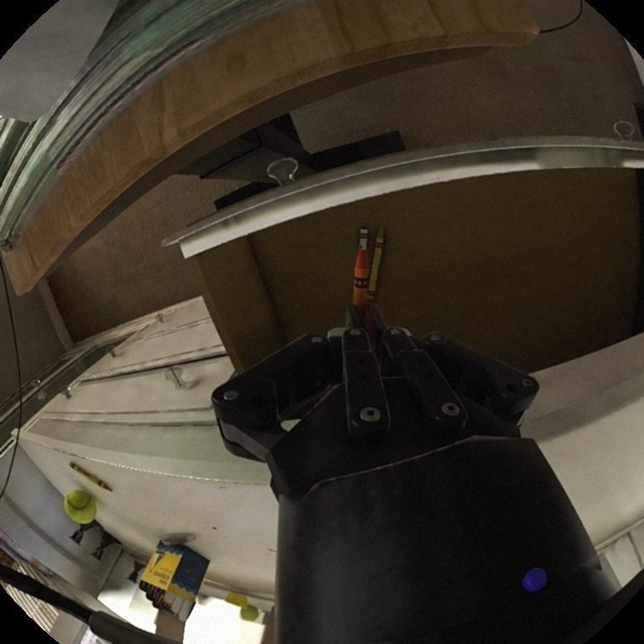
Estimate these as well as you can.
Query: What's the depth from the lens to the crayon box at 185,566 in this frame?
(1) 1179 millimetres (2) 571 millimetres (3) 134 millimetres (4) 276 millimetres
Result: 4
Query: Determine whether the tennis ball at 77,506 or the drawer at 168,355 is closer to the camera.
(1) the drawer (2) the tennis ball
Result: 2
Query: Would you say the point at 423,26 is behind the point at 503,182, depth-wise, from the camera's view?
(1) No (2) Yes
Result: 1
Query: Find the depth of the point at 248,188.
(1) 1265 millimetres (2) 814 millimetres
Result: 2
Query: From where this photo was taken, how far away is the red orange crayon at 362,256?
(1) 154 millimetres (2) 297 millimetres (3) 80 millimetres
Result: 1
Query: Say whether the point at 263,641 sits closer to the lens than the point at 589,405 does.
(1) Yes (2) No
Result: 2
